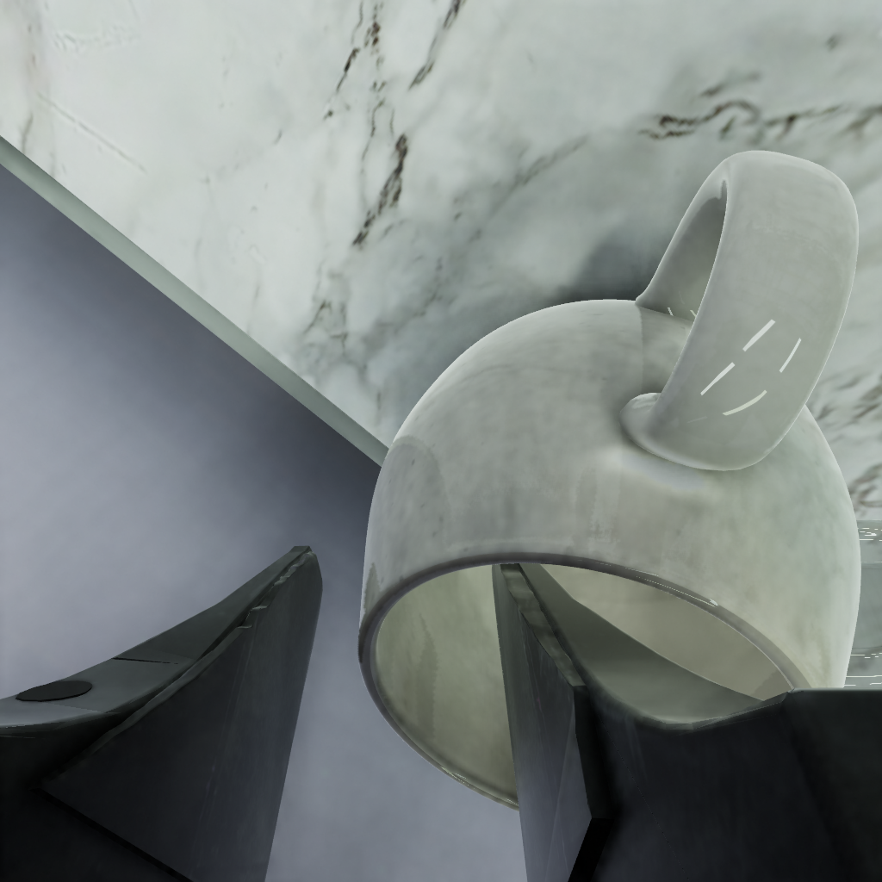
I need to move sideways to line up with pixel (329, 210), and the move is 0.8 in left.
The side of the gripper that pixel (169, 302) is on is the left.
The gap from the gripper tips to pixel (63, 124) is around 5.7 in.
Measured along the approach axis, the fingertips are short of pixel (329, 210) by 2.9 in.
